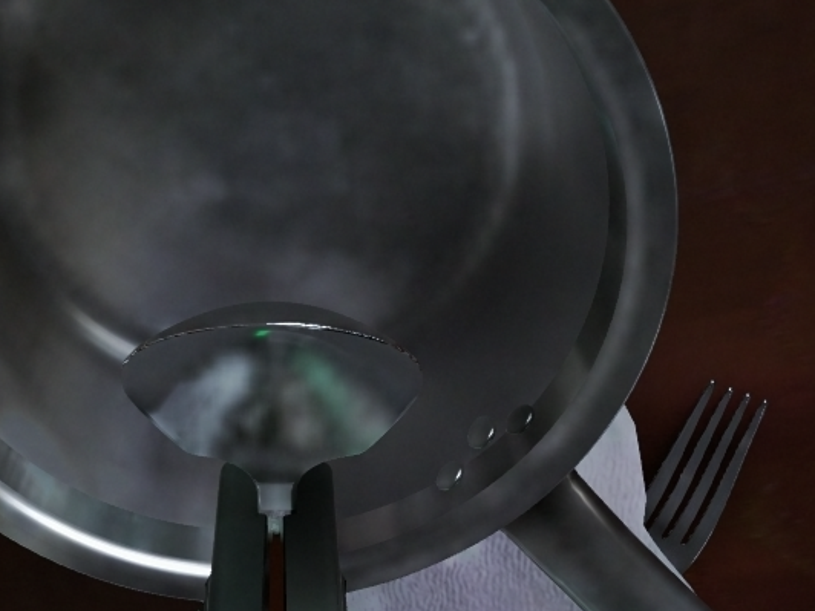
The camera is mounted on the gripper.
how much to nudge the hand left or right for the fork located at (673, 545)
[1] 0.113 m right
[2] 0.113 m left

[1]

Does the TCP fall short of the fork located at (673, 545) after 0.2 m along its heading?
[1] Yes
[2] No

[2]

